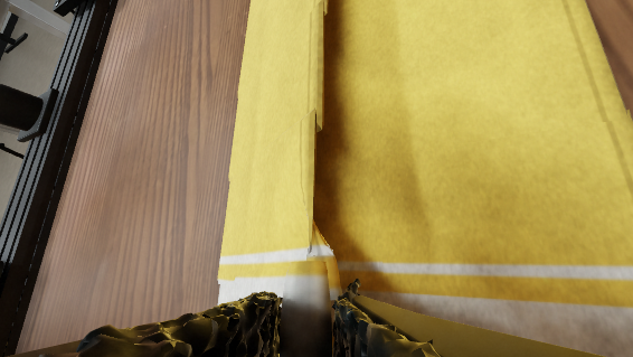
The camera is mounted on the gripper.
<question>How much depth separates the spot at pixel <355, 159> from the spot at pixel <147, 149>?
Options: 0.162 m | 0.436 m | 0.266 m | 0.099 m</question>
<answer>0.099 m</answer>
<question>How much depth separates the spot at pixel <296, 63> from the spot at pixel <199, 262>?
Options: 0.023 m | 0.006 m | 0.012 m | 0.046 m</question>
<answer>0.046 m</answer>
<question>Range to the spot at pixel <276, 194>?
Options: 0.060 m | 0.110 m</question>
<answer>0.110 m</answer>
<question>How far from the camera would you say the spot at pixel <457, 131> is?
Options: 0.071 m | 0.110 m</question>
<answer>0.110 m</answer>
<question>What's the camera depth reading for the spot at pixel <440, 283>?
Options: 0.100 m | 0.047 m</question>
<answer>0.100 m</answer>
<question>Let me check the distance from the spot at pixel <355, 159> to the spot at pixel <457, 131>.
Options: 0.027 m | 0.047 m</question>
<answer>0.047 m</answer>
